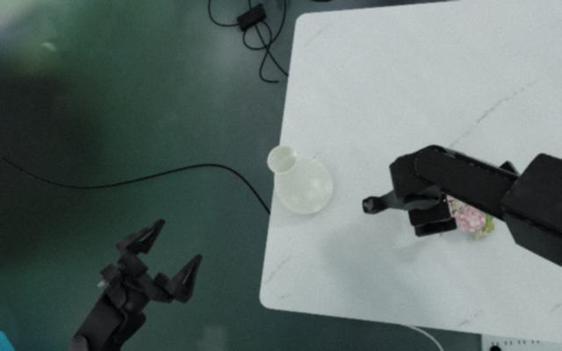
checking depth order, the black charger at (250,15) or the vase at (313,182) nearer the camera? Tell me briefly. The vase, I think.
Which object has the greater depth, the point at (126,253) or the point at (553,158)? Answer in a sentence. The point at (126,253) is the farther one.
How far from the camera would you say the point at (298,194) is? [cm] Answer in a sentence. That's 89.2 centimeters.
what depth is the point at (133,273) at
[cm] Tell me briefly. Roughly 80.4 centimeters from the viewpoint.
Estimate the camera's range to the point at (475,164). [cm] Answer in a sentence. I'd estimate 61.6 centimeters.
Distance of the point at (309,180) from camera < 40 centimeters? No
What's the z-distance of the point at (418,193) from the camera? [cm] Answer in a sentence. That's 69.5 centimeters.
